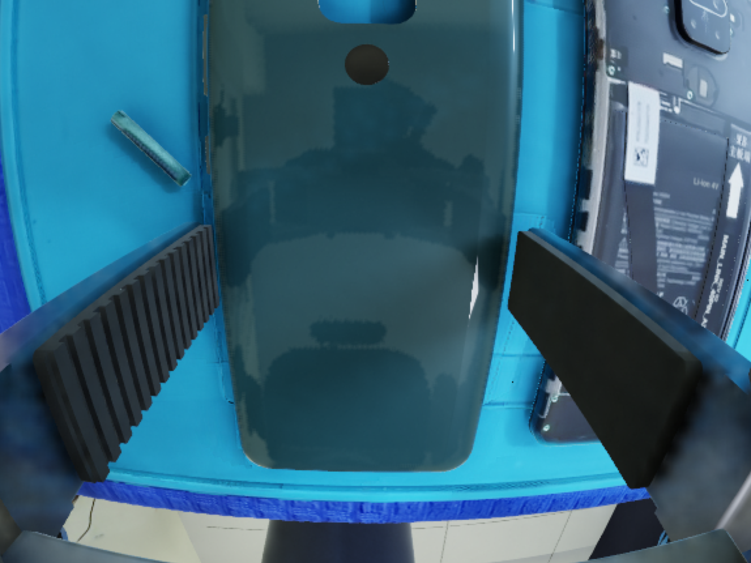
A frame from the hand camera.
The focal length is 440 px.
how about point [278, 538], up or down from the gripper's centerline in the gripper cam?
=> Down.
In this wrist-cam shot, is point [278, 538] on the left or the right side of the fingers?
=> Left.
depth from camera for point [278, 538]
Answer in inches. A rough figure will do. Say it as you would aloud.
=> Seventeen inches.
